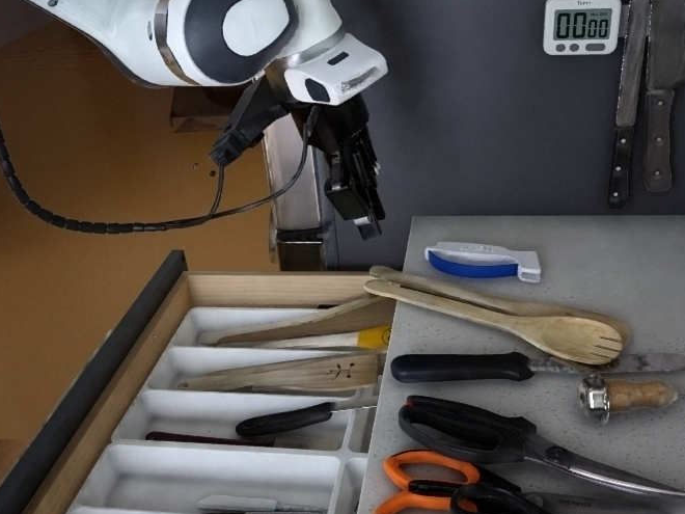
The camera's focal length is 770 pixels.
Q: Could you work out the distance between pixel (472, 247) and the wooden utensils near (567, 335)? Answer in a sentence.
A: Measured in 3D, the distance from pixel (472, 247) to the wooden utensils near (567, 335) is 199 millimetres.
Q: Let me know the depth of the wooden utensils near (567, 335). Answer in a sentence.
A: The distance from the camera to the wooden utensils near (567, 335) comes out to 779 millimetres.
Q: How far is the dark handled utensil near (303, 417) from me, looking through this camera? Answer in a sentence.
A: The estimated depth of the dark handled utensil near (303, 417) from the camera is 905 millimetres.
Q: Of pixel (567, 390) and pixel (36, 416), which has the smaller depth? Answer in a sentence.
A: Measured from the camera, the closer of pixel (567, 390) and pixel (36, 416) is pixel (567, 390).
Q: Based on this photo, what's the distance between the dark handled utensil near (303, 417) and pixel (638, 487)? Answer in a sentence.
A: The distance separating the dark handled utensil near (303, 417) and pixel (638, 487) is roughly 414 millimetres.
